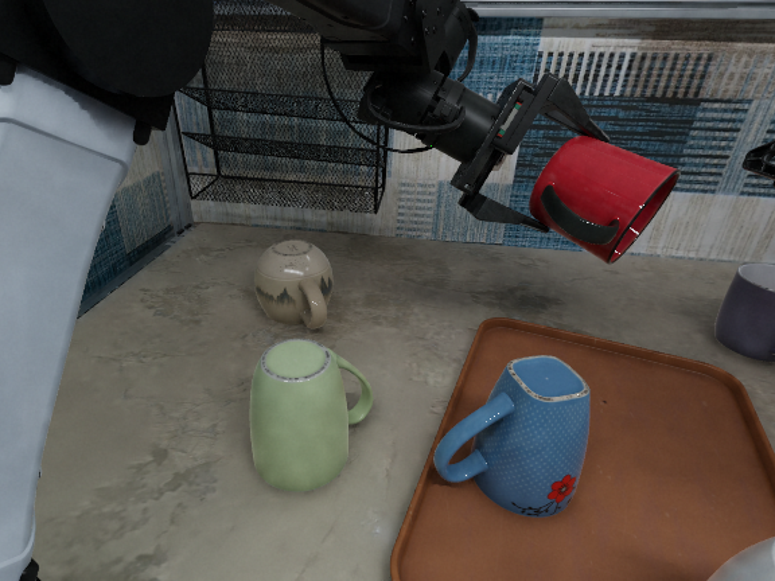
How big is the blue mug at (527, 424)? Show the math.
Actual span ≈ 12.3 cm
Opposite edges: (491, 500), (560, 359)
Span in the image = √((560 - 491)² + (500 - 359)²) = 157 px
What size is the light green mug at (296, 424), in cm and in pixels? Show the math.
Actual span ≈ 12.2 cm
Opposite edges: (269, 484), (330, 349)
Span in the image = √((330 - 269)² + (484 - 349)²) = 148 px
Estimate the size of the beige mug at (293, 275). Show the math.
Actual span ≈ 11.1 cm
Opposite edges: (286, 323), (299, 239)
Span in the image = √((299 - 286)² + (323 - 239)²) = 85 px
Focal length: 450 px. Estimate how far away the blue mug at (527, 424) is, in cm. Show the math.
Distance from the camera = focal length · actual span / span in the image = 450 · 12.3 / 157 = 35.3 cm
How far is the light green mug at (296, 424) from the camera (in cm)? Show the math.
Distance from the camera = focal length · actual span / span in the image = 450 · 12.2 / 148 = 37.1 cm
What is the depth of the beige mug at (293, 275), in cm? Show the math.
Distance from the camera = focal length · actual span / span in the image = 450 · 11.1 / 85 = 58.8 cm
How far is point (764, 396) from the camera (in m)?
0.47
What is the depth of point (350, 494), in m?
0.37
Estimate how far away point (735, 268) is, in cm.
74.0
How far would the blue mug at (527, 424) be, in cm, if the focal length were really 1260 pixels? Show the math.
Distance from the camera = focal length · actual span / span in the image = 1260 · 12.3 / 157 = 98.7 cm
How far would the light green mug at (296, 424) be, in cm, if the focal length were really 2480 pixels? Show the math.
Distance from the camera = focal length · actual span / span in the image = 2480 · 12.2 / 148 = 204.4 cm
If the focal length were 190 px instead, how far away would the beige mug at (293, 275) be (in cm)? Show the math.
Distance from the camera = focal length · actual span / span in the image = 190 · 11.1 / 85 = 24.8 cm
